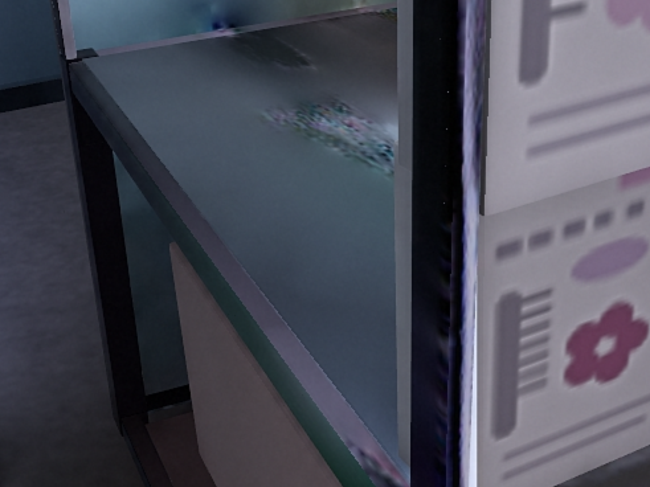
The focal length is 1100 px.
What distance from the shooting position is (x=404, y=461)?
322 mm

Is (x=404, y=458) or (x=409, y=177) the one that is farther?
(x=404, y=458)

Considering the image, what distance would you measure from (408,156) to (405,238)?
0.03 meters

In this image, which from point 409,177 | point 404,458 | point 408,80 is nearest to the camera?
point 408,80

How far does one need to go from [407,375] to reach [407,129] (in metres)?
0.08

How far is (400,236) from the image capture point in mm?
289

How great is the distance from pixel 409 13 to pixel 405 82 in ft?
0.05

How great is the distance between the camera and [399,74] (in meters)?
0.26

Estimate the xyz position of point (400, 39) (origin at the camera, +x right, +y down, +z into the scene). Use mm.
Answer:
(17, -46, 251)

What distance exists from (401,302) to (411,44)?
0.258 feet

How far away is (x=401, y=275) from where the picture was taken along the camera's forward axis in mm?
294

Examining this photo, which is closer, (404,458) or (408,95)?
(408,95)

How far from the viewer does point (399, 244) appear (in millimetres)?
291

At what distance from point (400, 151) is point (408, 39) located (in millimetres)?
29

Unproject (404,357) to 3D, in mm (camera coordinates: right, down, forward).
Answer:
(22, 32, 305)

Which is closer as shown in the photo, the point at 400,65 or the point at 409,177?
the point at 400,65

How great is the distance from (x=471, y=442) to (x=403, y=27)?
0.358ft

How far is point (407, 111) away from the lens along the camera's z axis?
0.26m

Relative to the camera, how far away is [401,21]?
9.79 inches

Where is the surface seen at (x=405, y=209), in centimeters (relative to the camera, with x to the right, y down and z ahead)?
(2.1, -0.9, 28.3)

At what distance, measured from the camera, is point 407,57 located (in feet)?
0.82

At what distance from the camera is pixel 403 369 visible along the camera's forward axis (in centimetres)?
30.8

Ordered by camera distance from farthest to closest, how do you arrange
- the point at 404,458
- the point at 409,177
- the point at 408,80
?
the point at 404,458
the point at 409,177
the point at 408,80
